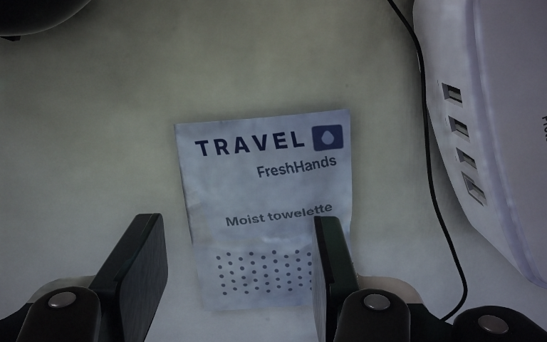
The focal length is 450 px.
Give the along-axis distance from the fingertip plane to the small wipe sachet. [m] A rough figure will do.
0.03
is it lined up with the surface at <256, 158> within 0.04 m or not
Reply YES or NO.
YES
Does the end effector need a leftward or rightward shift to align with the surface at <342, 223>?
right
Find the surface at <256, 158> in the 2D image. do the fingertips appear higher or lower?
lower
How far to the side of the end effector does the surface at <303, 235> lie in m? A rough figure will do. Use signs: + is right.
+0.02
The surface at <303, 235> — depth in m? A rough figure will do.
0.16
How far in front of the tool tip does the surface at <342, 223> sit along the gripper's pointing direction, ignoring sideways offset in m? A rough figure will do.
0.04
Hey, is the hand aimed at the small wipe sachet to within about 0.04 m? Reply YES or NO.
YES
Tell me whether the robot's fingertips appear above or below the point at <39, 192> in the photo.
below
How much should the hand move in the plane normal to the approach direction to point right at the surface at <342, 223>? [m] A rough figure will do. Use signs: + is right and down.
+0.03, +0.01
